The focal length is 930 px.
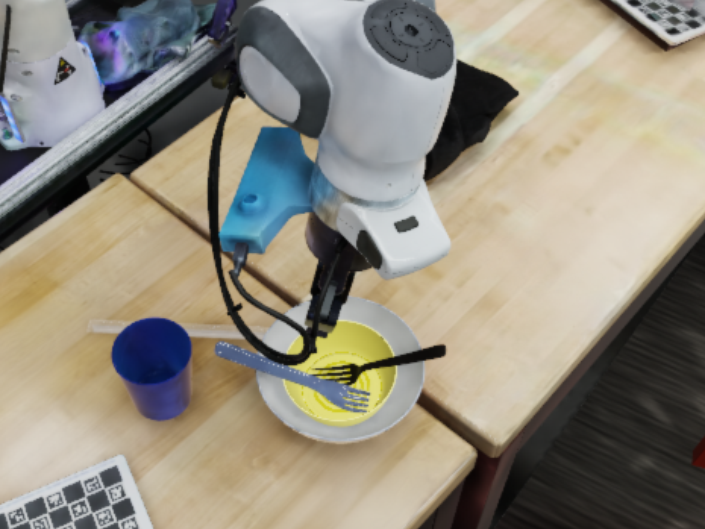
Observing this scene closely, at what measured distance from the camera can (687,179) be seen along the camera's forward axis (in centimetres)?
124.0

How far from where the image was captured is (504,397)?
40.62 inches

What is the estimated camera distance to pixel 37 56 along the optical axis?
120.0cm

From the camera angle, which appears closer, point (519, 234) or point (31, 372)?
point (31, 372)

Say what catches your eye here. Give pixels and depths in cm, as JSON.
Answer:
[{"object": "blue cup", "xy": [162, 349], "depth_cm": 100.7}, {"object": "black utensil", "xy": [385, 363], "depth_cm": 96.8}, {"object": "fork", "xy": [284, 372], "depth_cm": 96.2}]

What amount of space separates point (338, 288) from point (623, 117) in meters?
0.67

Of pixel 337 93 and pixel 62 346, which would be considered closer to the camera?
pixel 337 93

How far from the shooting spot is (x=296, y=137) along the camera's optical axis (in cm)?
81.2

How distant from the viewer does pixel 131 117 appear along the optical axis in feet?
4.41

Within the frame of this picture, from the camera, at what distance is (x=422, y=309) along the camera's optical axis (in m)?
1.10

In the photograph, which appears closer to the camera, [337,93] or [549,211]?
[337,93]

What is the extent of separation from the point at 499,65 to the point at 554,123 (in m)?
0.14

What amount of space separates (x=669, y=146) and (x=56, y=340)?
32.87 inches

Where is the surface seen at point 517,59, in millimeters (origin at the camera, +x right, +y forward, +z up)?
(241, 1383, 300)

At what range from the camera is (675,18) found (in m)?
1.39

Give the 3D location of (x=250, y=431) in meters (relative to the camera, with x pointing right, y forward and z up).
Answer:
(-0.110, 0.998, -0.180)

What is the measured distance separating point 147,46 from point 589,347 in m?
0.77

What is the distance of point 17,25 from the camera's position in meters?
1.15
